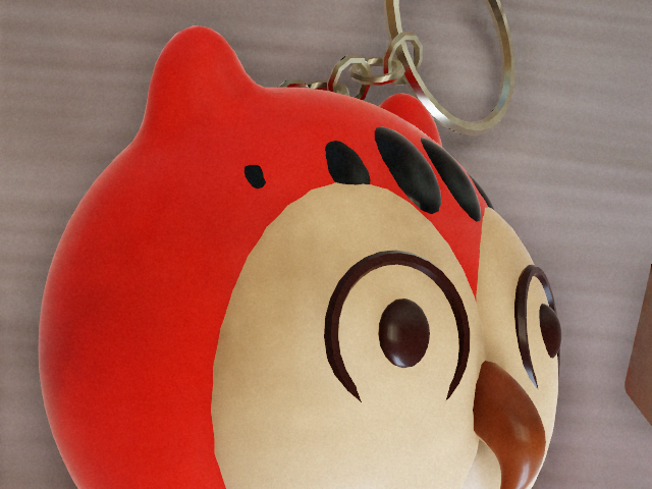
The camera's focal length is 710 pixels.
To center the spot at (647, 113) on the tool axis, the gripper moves 0.052m to the right and 0.012m up.
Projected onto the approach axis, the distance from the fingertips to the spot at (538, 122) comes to 0.038m.
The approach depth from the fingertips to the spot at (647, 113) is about 0.039m.
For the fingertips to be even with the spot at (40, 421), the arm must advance 0.014m.
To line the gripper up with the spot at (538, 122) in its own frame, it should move 0.035m to the right and 0.011m up.
